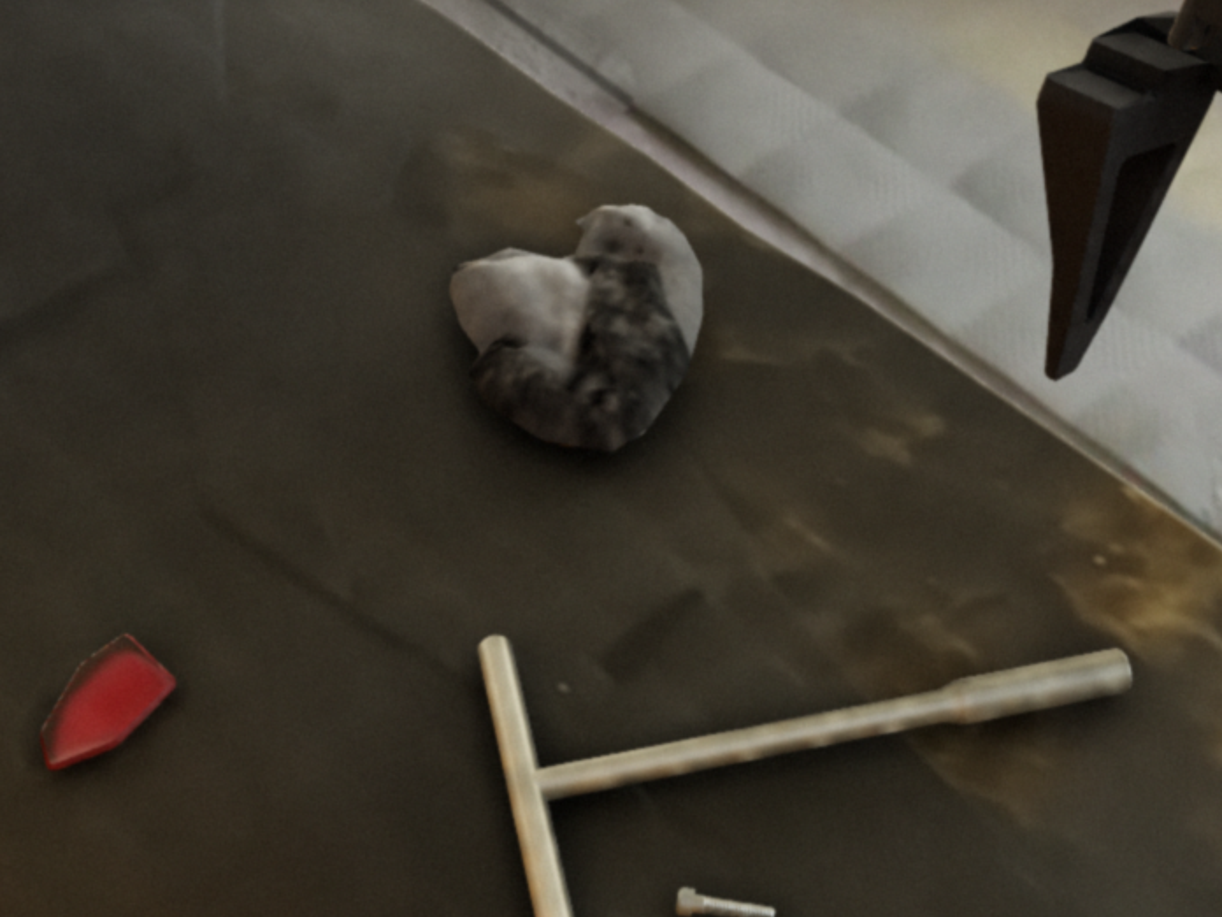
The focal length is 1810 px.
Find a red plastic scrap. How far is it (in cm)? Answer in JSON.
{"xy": [129, 687], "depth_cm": 50.6}
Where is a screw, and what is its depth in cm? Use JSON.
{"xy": [713, 907], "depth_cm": 45.9}
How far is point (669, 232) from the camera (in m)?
0.59
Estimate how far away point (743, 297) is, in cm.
59.6
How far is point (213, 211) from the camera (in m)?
0.63
